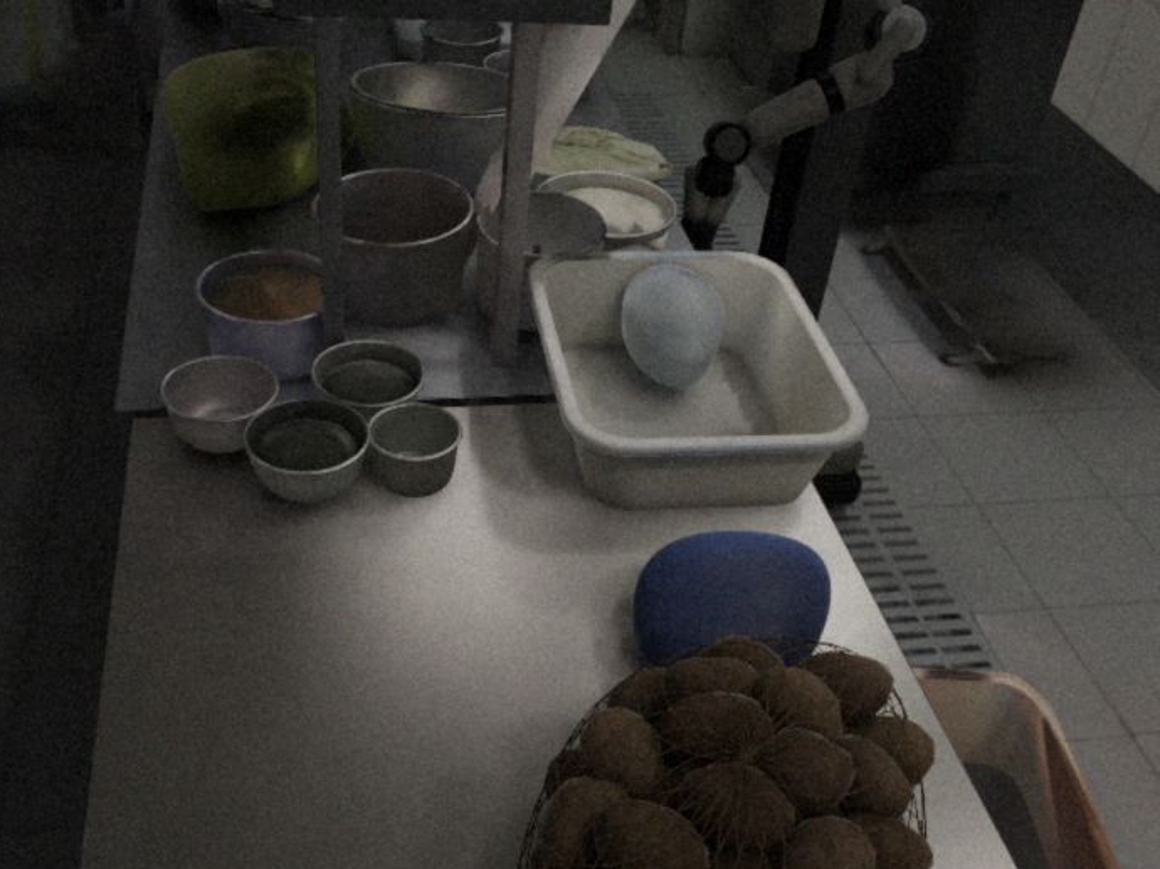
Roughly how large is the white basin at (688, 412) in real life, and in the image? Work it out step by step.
Actual span ≈ 28.6 cm
Edge pixels: (551, 382), (843, 369)
Span in pixels = sqrt((843 - 551)^2 + (382 - 369)^2) = 292 px
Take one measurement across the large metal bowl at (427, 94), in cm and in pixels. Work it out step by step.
Actual span ≈ 6.8 cm
Edge pixels: (426, 112), (431, 62)
Span in pixels = sqrt((431 - 426)^2 + (112 - 62)^2) = 50 px
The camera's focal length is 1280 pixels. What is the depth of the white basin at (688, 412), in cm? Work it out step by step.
Depth = focal length * actual span / span in pixels = 1280 * 28.6 / 292 = 125.4 cm
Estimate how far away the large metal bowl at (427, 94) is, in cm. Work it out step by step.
Depth = focal length * actual span / span in pixels = 1280 * 6.8 / 50 = 174.1 cm
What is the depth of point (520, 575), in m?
1.12
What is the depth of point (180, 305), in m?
1.43
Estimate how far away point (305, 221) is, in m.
1.60
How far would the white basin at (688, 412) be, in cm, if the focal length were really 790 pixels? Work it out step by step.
Depth = focal length * actual span / span in pixels = 790 * 28.6 / 292 = 77.4 cm
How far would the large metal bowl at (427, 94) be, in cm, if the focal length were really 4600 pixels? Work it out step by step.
Depth = focal length * actual span / span in pixels = 4600 * 6.8 / 50 = 625.6 cm
